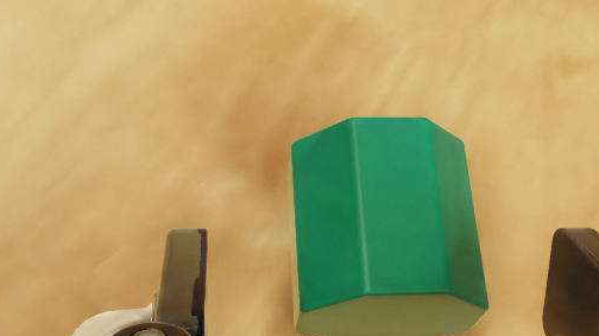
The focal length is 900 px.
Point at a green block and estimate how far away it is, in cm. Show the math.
Position in the image: (386, 184)
Endpoints: (289, 236), (476, 226)
Size in pixels = √((476 - 289)² + (236 - 226)²) = 187 px
True size ≈ 3.8 cm
Depth = focal length · true size / size in pixels = 900 · 3.8 / 187 = 18.3 cm
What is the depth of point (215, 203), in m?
0.213
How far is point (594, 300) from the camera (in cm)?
14.5
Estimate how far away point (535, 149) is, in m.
0.222
